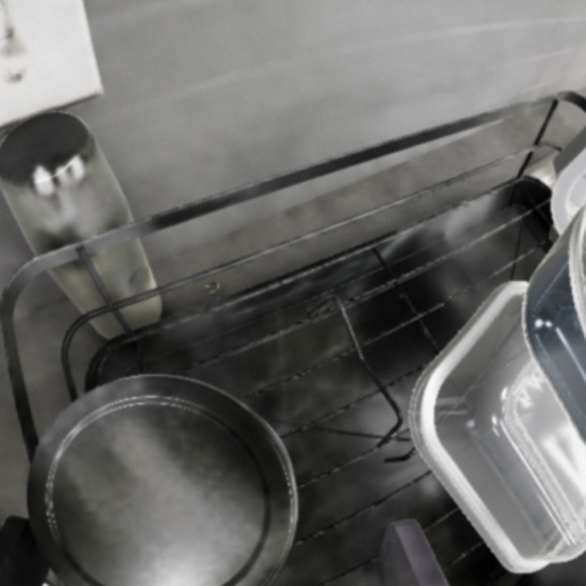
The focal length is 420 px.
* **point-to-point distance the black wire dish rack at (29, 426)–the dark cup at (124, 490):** 69 millimetres
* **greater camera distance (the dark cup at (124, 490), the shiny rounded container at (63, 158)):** The shiny rounded container
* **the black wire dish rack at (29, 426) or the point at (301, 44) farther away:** The point at (301, 44)
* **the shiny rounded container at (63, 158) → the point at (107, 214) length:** 34 millimetres
